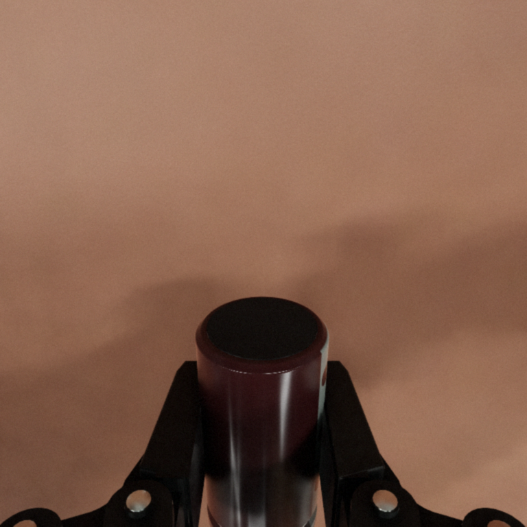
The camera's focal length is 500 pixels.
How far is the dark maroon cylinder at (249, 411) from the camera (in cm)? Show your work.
Actual span ≈ 2.8 cm
Opposite edges: (201, 411), (323, 411)
Apparent span = 323 − 201 = 122 px
Distance from the camera = focal length × actual span ÷ apparent span = 500 × 2.8 ÷ 122 = 11.5 cm
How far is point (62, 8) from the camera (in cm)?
13.1
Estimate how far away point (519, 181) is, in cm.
14.9
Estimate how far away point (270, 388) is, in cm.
10.1
